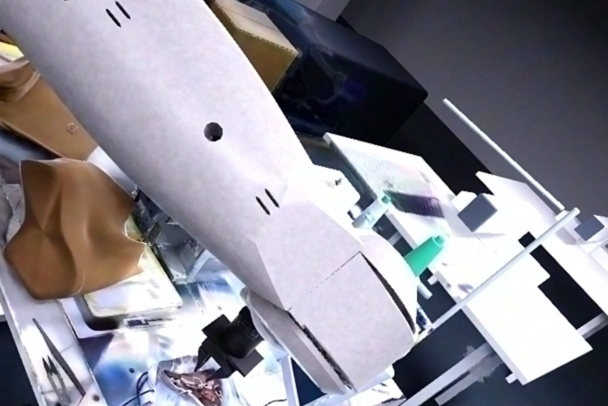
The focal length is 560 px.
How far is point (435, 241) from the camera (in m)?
1.47
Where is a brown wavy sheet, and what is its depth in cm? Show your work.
Pixel: (75, 256)
Edge pixels: (69, 158), (76, 296)
Size in pixels = √((76 - 69)² + (296 - 158)²) = 138 px
Actual size ≈ 24.5 cm
Distance = focal length × actual size / size in pixels = 560 × 24.5 / 138 = 99.4 cm
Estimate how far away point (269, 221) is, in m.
0.34
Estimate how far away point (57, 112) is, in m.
1.38
